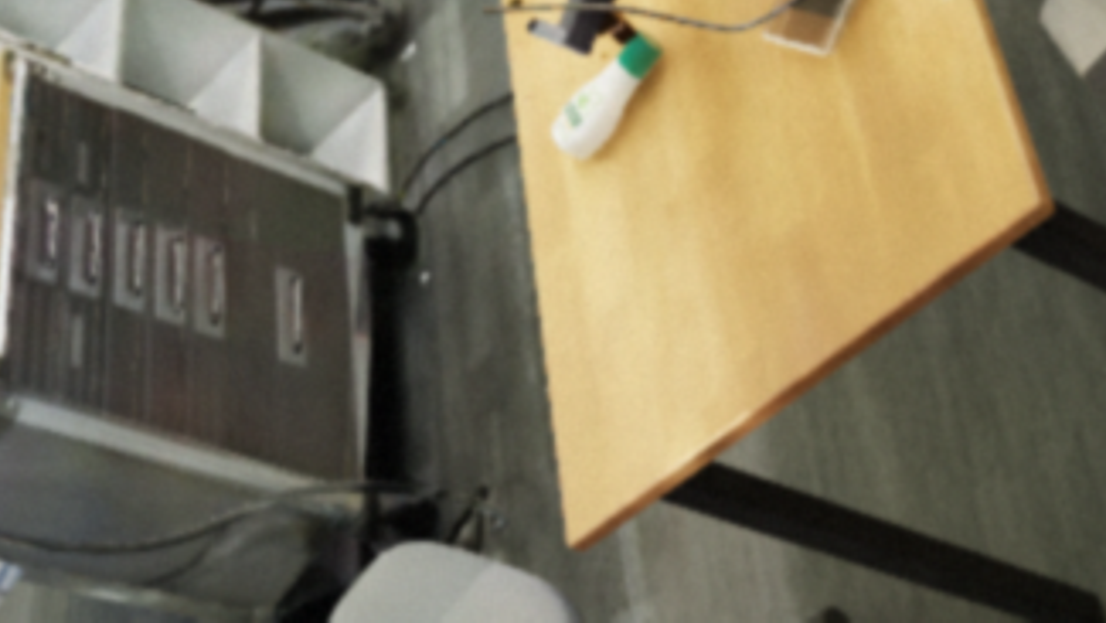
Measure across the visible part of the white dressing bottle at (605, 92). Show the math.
Physical size ~ 15.1 cm
Edges: (566, 153), (646, 32)
Size in the image = sqrt((646 - 566)**2 + (153 - 32)**2) = 145 px
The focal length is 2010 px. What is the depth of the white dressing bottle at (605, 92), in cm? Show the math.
Distance from the camera = focal length * physical size / size in the image = 2010 * 15.1 / 145 = 209.3 cm
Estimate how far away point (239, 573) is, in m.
3.398
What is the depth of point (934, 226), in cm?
166.3
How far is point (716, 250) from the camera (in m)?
1.883
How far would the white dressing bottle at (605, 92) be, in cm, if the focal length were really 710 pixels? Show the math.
Distance from the camera = focal length * physical size / size in the image = 710 * 15.1 / 145 = 73.9 cm
